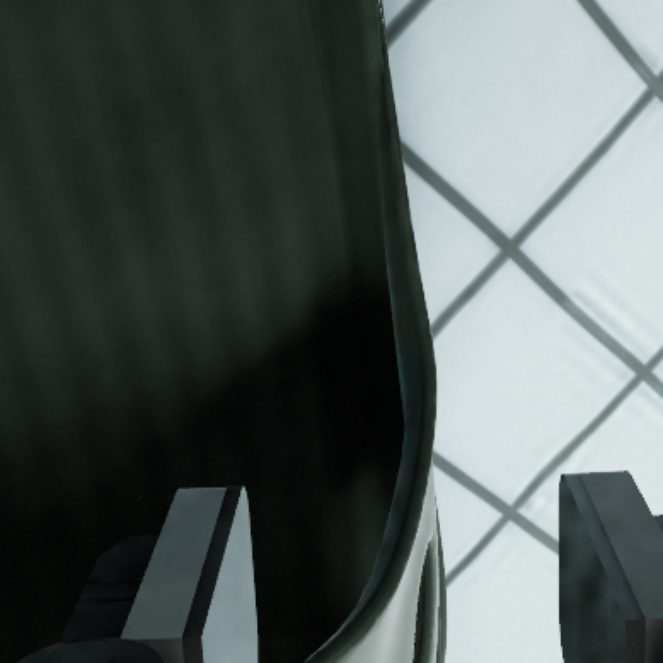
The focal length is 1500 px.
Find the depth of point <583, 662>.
14.3 cm
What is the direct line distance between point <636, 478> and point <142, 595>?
19.6 cm
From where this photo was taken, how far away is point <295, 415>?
25.0 cm
